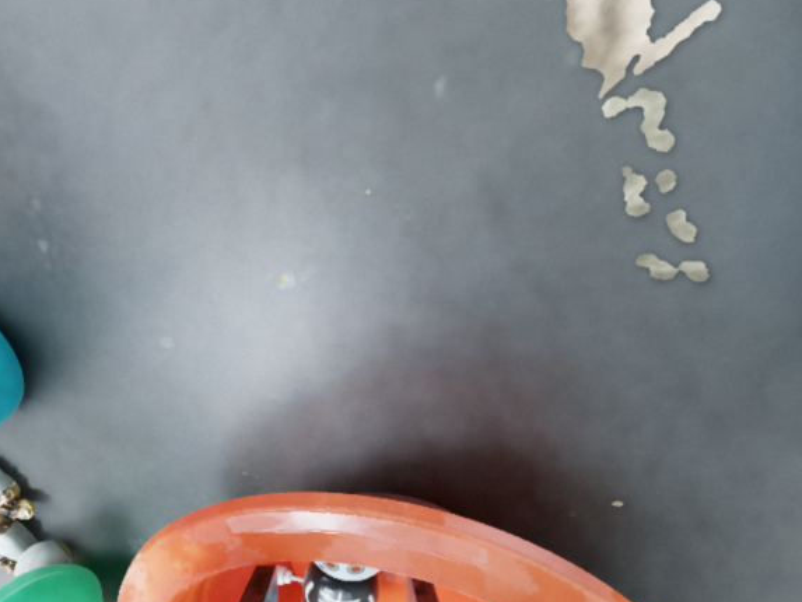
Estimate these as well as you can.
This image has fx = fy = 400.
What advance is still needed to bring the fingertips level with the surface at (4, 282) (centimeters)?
Still 1.9 cm.
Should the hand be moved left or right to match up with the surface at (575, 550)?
Right for the surface at (575, 550).
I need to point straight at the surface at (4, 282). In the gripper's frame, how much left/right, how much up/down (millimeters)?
It's 127 mm left and 106 mm up.
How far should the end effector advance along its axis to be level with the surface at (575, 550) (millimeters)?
9 mm from the fingertips.
